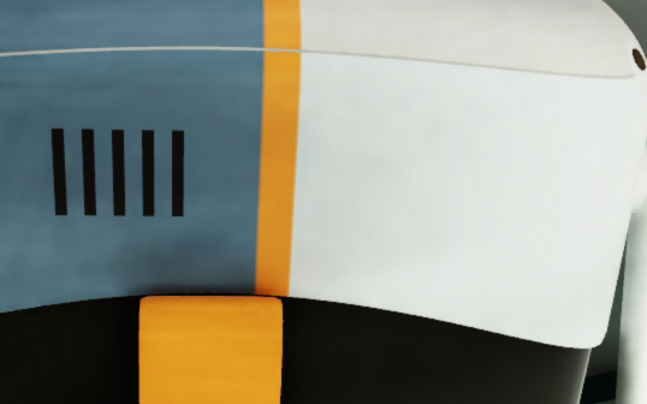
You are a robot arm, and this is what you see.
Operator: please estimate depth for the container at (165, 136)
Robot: About 6.9 inches.
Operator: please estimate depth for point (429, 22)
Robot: About 7.0 inches.
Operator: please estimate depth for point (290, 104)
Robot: About 6.9 inches.
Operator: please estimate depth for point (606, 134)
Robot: About 7.6 inches.
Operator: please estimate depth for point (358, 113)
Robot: About 7.0 inches.
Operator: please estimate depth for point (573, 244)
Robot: About 7.9 inches.
